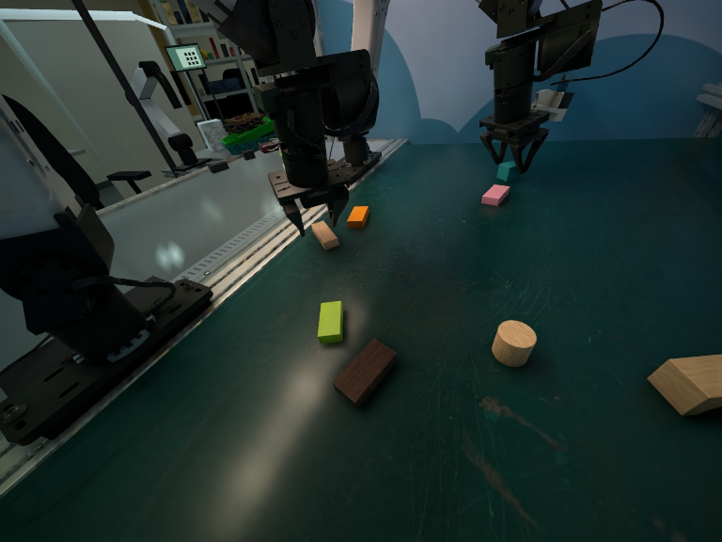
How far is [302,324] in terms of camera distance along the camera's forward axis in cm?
29.9

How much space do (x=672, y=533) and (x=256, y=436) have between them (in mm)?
272

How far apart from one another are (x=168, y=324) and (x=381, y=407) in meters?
0.263

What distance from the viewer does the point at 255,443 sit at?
20.7cm

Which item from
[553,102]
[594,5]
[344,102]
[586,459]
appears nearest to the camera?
[586,459]

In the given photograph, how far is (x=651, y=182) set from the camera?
0.447 metres

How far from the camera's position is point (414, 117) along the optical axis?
2.786 ft

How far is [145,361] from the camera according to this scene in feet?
0.938

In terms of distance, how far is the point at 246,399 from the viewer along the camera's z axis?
0.777 ft

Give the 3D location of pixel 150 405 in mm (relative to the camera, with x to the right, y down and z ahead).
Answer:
(-203, 129, 245)

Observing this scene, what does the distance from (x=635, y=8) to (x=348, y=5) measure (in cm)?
69.5

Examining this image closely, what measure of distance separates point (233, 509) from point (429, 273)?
11.48 inches

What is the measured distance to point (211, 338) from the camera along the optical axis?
0.987ft

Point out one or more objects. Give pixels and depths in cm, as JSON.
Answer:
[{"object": "green block", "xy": [335, 327], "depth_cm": 27.1}, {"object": "natural wood arch block", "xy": [680, 379], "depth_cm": 18.2}, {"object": "dark brown wood block", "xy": [359, 382], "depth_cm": 22.0}, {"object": "pink block", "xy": [488, 199], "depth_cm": 45.4}, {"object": "natural wood cylinder block", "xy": [512, 336], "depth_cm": 21.7}]

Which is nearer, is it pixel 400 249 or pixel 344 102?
pixel 344 102

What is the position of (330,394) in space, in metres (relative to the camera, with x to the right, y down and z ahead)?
(-0.028, 0.112, 0.230)

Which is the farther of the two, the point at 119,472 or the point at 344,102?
the point at 344,102

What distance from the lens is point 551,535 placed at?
5.85 inches
